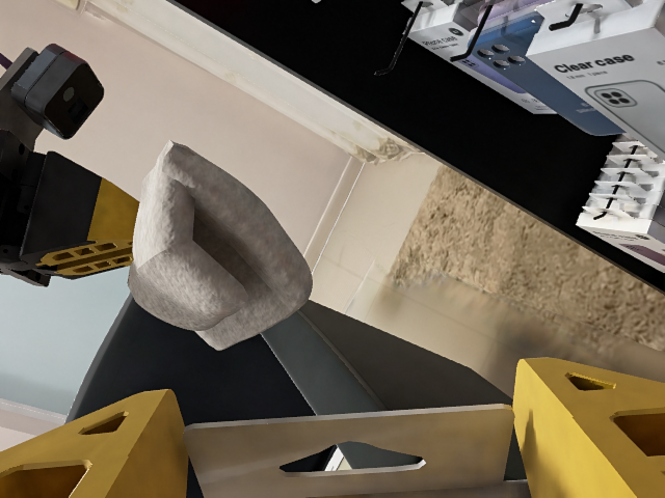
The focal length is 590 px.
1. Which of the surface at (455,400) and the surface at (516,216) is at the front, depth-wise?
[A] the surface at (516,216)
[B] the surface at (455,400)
[B]
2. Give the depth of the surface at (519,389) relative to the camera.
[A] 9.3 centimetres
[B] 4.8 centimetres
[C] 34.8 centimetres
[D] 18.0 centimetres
[A]
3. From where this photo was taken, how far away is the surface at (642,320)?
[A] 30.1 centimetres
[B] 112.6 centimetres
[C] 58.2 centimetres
[B]
